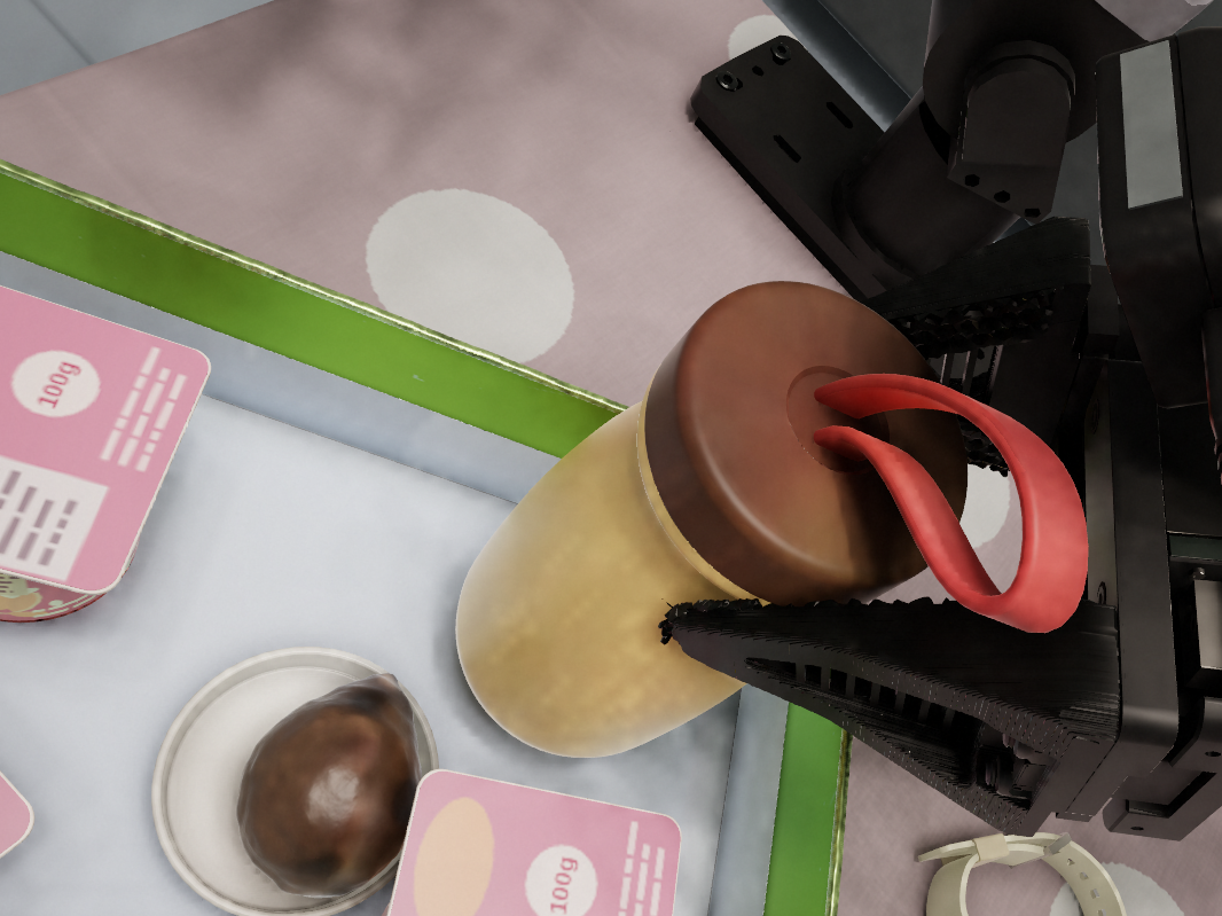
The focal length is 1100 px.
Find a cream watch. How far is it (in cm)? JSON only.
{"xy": [942, 901], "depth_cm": 34.4}
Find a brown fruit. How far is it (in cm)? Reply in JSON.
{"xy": [336, 780], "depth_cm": 24.9}
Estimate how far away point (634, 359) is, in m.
0.397
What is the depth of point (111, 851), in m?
0.263
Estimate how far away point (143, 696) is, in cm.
28.0
